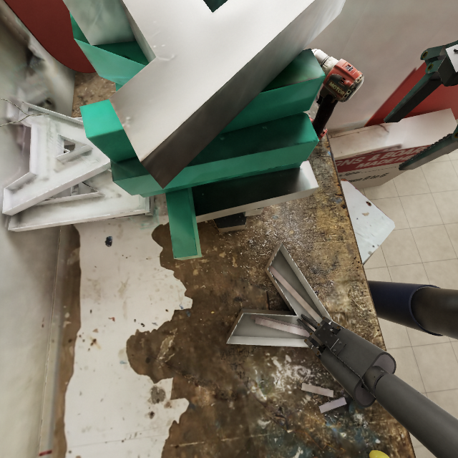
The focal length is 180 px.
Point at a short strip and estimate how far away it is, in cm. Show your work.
Position in the image: (332, 403)
Opposite edges: (319, 409), (345, 400)
Span in pixels = sqrt((345 - 319)^2 + (409 - 400)^2) = 28 px
Real span ≈ 6.8 cm
Depth = focal length * real span / span in pixels = 180 * 6.8 / 28 = 43.7 cm
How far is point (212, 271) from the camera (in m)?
0.529
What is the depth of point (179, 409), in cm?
45.3
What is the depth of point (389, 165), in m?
1.236
